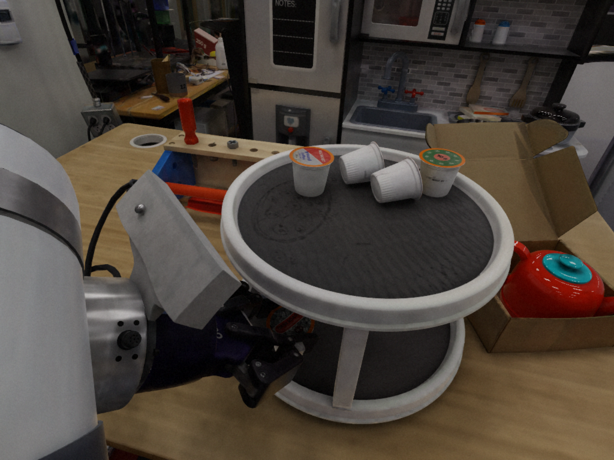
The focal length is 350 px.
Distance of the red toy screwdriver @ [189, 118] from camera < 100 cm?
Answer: Yep.
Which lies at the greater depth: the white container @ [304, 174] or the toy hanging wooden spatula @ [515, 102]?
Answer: It's the toy hanging wooden spatula.
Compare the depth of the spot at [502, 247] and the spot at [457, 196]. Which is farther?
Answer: That would be the spot at [457, 196].
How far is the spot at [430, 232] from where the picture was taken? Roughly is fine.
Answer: 36 cm.
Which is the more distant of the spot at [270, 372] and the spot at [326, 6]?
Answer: The spot at [326, 6] sits farther back.
